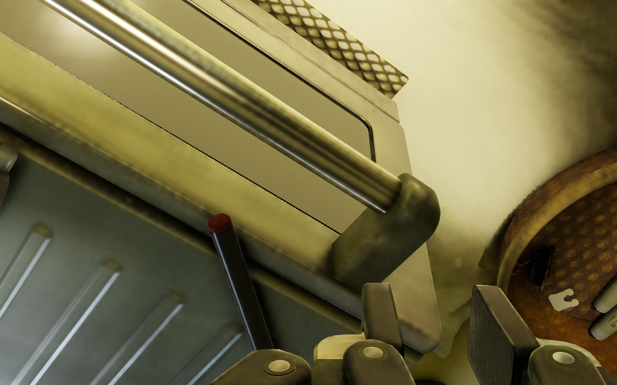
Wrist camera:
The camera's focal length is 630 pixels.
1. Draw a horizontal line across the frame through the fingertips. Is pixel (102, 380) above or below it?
below
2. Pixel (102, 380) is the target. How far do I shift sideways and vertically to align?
126 millimetres to the left, 78 millimetres down
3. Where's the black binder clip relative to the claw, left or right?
right
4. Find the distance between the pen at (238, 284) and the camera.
roughly 239 millimetres
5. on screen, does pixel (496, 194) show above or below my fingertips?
above
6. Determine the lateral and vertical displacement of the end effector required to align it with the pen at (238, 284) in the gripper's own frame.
59 millimetres to the left, 17 millimetres down
